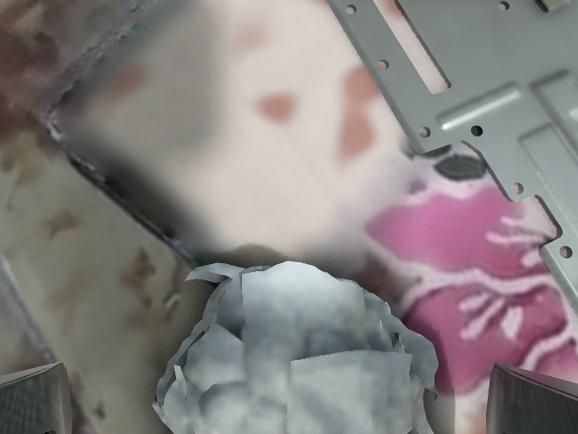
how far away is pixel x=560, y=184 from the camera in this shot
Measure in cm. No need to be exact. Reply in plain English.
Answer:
It's roughly 12 cm from the lens.
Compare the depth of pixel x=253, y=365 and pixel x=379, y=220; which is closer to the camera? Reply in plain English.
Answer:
It's pixel x=253, y=365.
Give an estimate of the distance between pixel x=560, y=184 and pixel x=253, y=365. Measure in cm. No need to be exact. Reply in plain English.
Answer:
Roughly 8 cm.
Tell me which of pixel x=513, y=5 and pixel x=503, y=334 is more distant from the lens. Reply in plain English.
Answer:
Pixel x=513, y=5 is the more distant one.
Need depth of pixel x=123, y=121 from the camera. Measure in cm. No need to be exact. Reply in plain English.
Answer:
Roughly 13 cm from the viewpoint.
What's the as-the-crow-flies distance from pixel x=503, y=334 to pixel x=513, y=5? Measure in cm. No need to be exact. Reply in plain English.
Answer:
My estimate is 8 cm.
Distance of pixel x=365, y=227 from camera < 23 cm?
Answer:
yes
